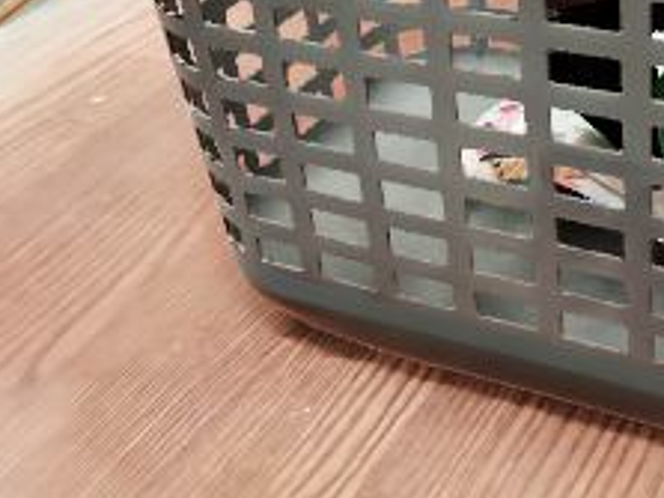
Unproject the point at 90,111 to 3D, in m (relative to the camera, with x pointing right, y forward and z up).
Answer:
(-0.144, 0.832, 0.082)

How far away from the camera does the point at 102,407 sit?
23.37 inches

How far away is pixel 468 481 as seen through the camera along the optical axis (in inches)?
20.95

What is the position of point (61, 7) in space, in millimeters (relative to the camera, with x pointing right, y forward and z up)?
(-191, 976, 170)

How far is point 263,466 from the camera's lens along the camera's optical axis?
55.2 centimetres

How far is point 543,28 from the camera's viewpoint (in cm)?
44.3

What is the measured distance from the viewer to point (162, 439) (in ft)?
1.88

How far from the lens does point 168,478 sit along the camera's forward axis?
552 mm

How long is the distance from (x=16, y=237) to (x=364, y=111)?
10.96 inches

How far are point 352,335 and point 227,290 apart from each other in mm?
90

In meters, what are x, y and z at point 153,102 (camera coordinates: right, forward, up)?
(-0.107, 0.835, 0.088)

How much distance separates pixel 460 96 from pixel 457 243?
0.24m

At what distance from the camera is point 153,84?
2.808ft

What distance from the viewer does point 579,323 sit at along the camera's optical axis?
56.3 centimetres

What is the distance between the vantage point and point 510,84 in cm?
46.3
